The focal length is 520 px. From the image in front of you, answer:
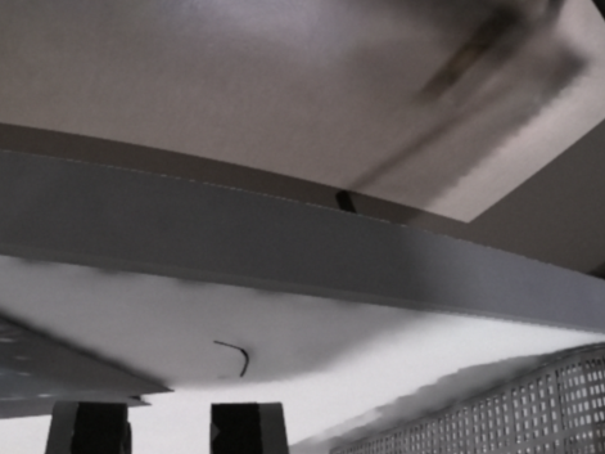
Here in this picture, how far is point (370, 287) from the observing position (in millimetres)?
130

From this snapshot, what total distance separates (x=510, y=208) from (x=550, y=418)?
134.5 cm

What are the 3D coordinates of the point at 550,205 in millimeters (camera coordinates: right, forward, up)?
(734, 1429, 78)

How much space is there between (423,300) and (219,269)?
0.06 metres

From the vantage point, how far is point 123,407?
92 mm

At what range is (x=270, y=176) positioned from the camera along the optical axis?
3.950 ft

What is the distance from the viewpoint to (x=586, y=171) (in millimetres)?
1291

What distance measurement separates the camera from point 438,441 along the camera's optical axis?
259mm

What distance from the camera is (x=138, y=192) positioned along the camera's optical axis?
111 millimetres

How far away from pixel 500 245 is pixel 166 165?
1.08m

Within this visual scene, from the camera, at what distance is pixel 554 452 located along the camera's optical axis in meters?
0.18

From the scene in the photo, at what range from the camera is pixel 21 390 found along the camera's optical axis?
0.563 feet

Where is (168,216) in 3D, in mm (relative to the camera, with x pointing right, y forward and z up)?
(-29, 112, 2)
